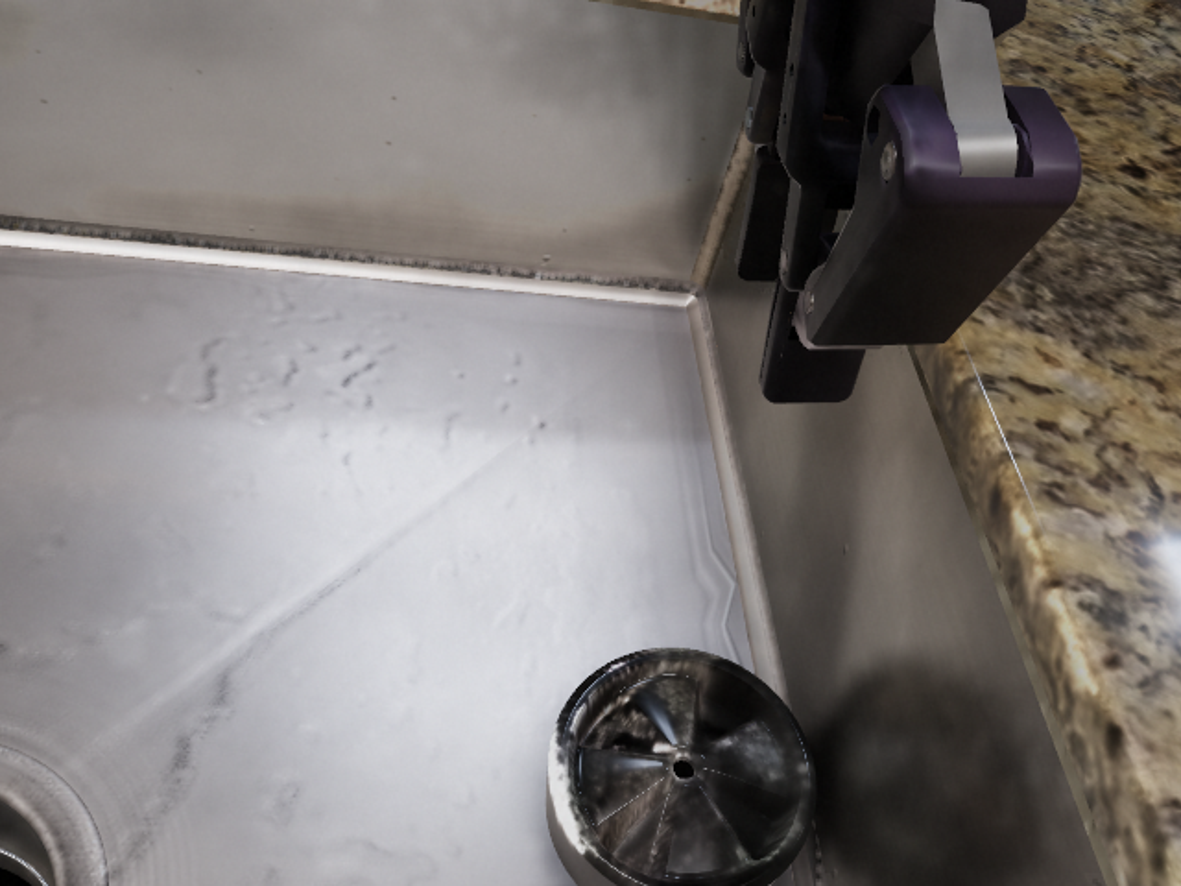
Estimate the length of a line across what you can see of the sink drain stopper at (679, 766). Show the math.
True size ≈ 8.1 cm
Edges: (548, 766), (813, 766)
Apparent size = 813 - 548 = 265 px
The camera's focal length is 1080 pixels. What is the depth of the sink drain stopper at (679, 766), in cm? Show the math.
Depth = focal length · true size / apparent size = 1080 · 8.1 / 265 = 33.0 cm
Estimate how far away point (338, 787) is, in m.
0.329
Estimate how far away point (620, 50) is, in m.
0.409
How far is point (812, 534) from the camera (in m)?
0.355
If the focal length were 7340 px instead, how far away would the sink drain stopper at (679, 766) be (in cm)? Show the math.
Depth = focal length · true size / apparent size = 7340 · 8.1 / 265 = 224.4 cm
